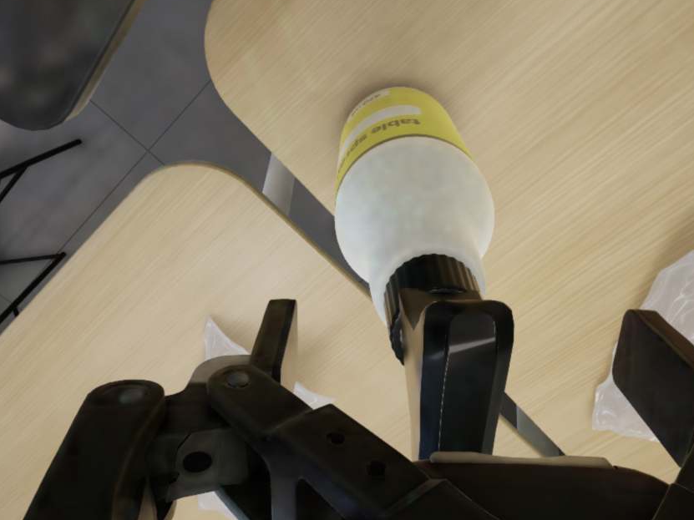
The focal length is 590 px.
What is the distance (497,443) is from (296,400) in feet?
1.322

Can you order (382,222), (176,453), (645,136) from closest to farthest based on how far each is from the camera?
(176,453) < (382,222) < (645,136)

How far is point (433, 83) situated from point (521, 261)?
0.433 feet

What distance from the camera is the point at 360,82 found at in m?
0.344

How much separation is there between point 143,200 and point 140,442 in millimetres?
306

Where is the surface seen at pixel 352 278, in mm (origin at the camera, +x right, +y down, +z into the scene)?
(3, 13, 408)

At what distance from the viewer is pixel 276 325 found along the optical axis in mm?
138

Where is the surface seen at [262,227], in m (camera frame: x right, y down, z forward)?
(-0.055, -0.021, 0.386)

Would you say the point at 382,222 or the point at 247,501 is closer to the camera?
the point at 247,501

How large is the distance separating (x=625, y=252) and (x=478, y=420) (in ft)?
0.975

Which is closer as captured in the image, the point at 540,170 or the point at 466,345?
the point at 466,345

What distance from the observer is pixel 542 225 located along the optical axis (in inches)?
15.06

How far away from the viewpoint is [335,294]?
1.337 ft

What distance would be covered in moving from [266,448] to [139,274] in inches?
13.12

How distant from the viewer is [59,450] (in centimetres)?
9.1

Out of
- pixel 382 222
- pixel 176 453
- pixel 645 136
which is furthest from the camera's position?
pixel 645 136

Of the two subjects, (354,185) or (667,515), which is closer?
(667,515)

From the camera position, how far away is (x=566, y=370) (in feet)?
1.422

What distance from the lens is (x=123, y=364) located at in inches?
17.09

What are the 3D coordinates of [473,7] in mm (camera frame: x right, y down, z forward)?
(68, -137, 326)

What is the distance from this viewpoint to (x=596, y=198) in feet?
1.227

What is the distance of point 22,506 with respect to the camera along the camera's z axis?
500 millimetres

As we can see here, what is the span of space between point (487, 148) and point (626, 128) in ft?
0.269
